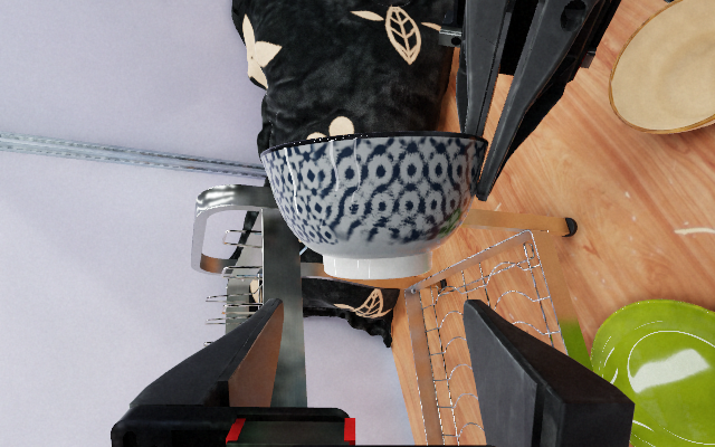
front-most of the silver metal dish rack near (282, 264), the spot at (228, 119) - the silver metal dish rack near (282, 264)
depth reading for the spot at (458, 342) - 628 millimeters
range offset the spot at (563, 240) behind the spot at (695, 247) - 121 millimeters
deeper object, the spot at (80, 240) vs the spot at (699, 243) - the spot at (80, 240)
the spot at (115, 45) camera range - 702 millimeters
